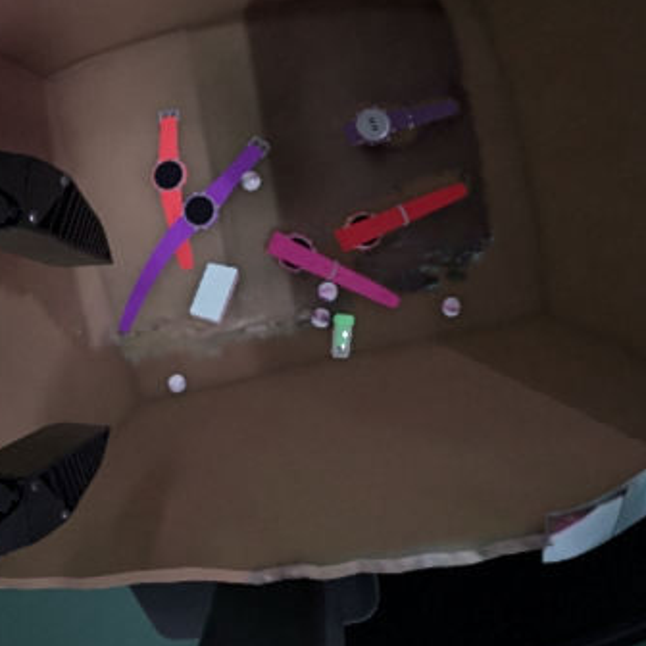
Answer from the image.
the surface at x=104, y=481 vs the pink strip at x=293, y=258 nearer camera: The surface at x=104, y=481
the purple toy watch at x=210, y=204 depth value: 42 centimeters
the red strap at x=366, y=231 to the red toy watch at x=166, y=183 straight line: 20 centimeters
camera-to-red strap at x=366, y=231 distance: 41 centimeters
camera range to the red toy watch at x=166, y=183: 42 centimeters
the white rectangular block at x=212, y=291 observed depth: 42 centimeters
